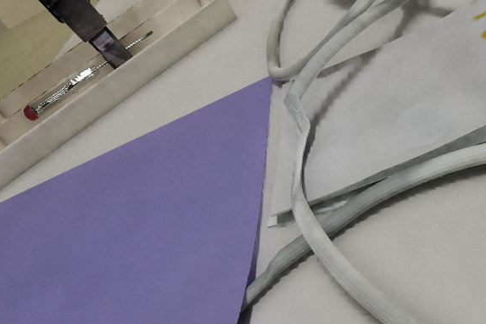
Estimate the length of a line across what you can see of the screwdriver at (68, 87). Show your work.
Real size ≈ 9.0 cm
Edges: (25, 116), (107, 62)
Size in the image = √((107 - 25)² + (116 - 62)²) = 98 px
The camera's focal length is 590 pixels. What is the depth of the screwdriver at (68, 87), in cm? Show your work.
Depth = focal length · real size / size in the image = 590 · 9.0 / 98 = 54.2 cm
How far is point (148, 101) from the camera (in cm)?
50.8
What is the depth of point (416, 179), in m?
0.25
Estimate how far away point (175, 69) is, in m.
0.54
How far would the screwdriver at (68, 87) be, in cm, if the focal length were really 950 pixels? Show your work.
Depth = focal length · real size / size in the image = 950 · 9.0 / 98 = 87.2 cm
